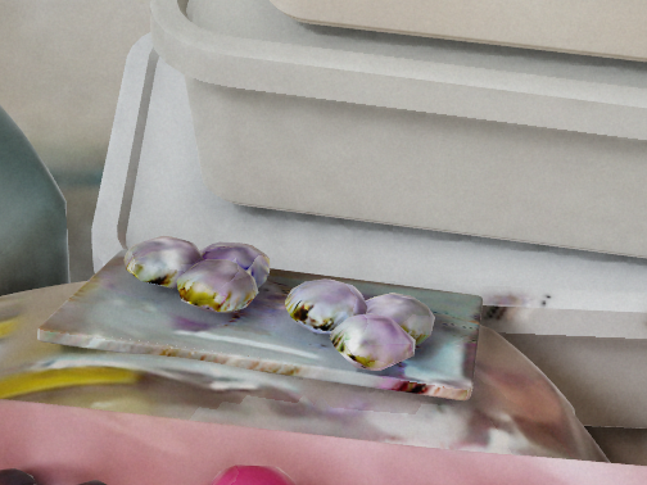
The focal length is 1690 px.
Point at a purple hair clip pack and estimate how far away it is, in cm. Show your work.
Position in the image: (181, 312)
Endpoints: (84, 284), (478, 339)
Size in the image = √((478 − 84)² + (339 − 284)²) = 398 px
Actual size ≈ 8.4 cm
Depth = focal length × actual size ÷ size in the image = 1690 × 8.4 ÷ 398 = 35.7 cm
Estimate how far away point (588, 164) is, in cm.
37.8
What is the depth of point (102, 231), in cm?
39.6
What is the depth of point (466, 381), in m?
0.341
